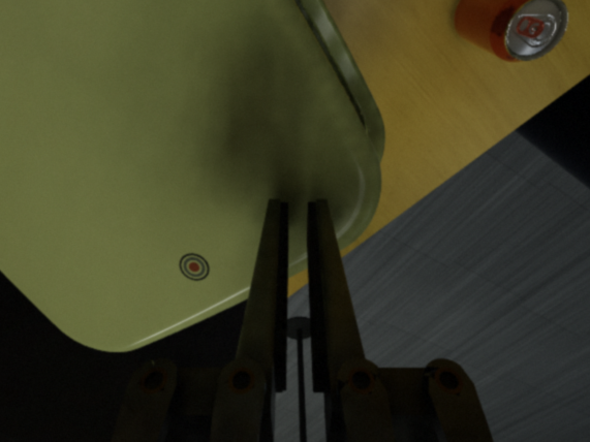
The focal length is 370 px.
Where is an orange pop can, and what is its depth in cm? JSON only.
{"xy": [499, 31], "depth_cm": 33.3}
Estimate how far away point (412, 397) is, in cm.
8.3
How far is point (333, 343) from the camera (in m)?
0.093
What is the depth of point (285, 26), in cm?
13.0
